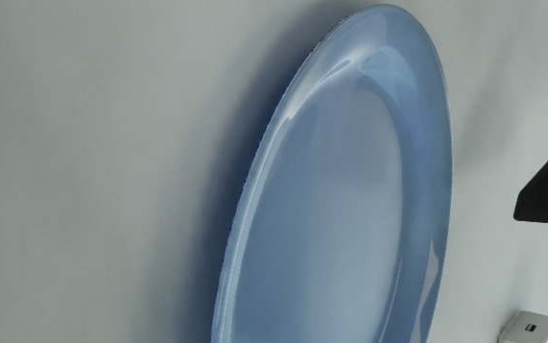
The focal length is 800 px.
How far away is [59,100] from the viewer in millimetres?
153

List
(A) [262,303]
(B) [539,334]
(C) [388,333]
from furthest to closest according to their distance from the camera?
(B) [539,334] > (C) [388,333] > (A) [262,303]

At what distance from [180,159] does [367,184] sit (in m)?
0.110

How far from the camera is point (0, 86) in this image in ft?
0.459

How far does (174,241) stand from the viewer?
0.193 meters

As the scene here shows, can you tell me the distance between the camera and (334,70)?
237mm

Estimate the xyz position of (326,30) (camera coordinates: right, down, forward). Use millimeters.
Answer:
(16, -43, 245)

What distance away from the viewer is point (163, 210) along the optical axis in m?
0.187

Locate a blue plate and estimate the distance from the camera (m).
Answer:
[323, 215], 0.257 m

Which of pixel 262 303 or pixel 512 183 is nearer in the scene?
pixel 262 303

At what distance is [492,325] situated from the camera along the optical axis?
50.7 centimetres

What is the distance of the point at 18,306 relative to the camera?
15.2 cm

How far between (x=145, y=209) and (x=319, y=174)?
8.1cm

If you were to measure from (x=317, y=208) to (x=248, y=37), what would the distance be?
68 mm

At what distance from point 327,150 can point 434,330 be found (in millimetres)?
178

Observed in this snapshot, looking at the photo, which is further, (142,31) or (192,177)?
(192,177)

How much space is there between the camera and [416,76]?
286mm

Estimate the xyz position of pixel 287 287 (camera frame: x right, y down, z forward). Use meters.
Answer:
(0.004, 0.035, 0.243)
